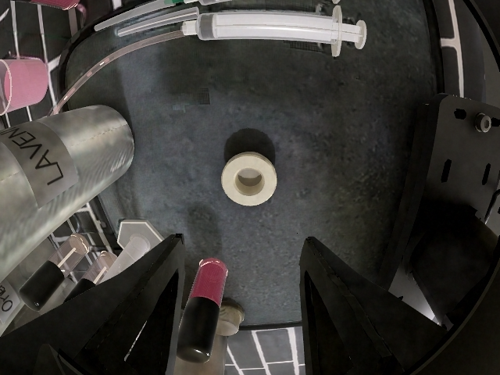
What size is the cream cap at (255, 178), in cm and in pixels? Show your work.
Physical size ≈ 3.4 cm
Endpoints: (221, 178), (276, 178)
Size in pixels = 276 − 221 = 55 px
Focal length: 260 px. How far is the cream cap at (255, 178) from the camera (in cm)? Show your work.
Depth = focal length × physical size ÷ size in pixels = 260 × 3.4 ÷ 55 = 16.1 cm
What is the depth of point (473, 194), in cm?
12.6
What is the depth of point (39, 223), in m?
0.085
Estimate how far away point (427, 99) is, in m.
0.146
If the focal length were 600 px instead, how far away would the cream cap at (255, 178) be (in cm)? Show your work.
Depth = focal length × physical size ÷ size in pixels = 600 × 3.4 ÷ 55 = 37.1 cm
